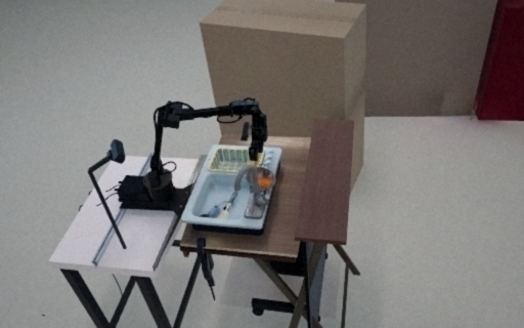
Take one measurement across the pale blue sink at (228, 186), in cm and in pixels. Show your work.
Real size ≈ 27.5 cm
Edge pixels: (197, 179), (273, 197)
Size in pixels = √((273 − 197)² + (197 − 179)²) = 78 px
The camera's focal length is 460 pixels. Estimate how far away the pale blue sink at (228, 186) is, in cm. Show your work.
Depth = focal length × real size / size in pixels = 460 × 27.5 / 78 = 162.2 cm
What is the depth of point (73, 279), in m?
1.659
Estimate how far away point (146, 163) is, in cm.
190.5
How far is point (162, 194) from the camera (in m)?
1.648
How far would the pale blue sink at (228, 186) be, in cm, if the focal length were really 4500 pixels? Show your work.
Depth = focal length × real size / size in pixels = 4500 × 27.5 / 78 = 1586.5 cm
